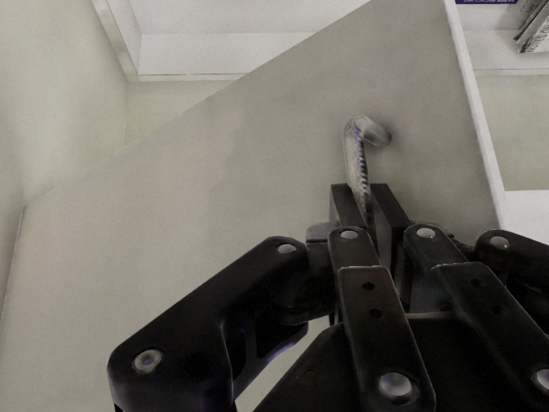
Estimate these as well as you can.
(1) How much is the distance from pixel (541, 272) to pixel (41, 97) in metres?
Solution: 0.555m.
(2) how far apart pixel (349, 248) and pixel (89, 170)
(in metres)
Solution: 0.319m.
(3) Estimate the depth separation of pixel (41, 97) relative to pixel (89, 170). (in metres)
Solution: 0.145m.
(4) Find out if pixel (170, 271) is farther than 0.6m from the camera
Write 1 for yes and 0 for no.
Solution: 0
(5) Please report the distance between the lens and pixel (491, 280). (in metres)
Solution: 0.100m.
(6) How far is pixel (349, 248) from where the picture was taken in metres?
Solution: 0.122m.
(7) Using depth, how far is pixel (170, 271) from pixel (491, 280) in metres?
Solution: 0.209m.
(8) How far does the camera sit from pixel (541, 272) in metres?
Solution: 0.113m.
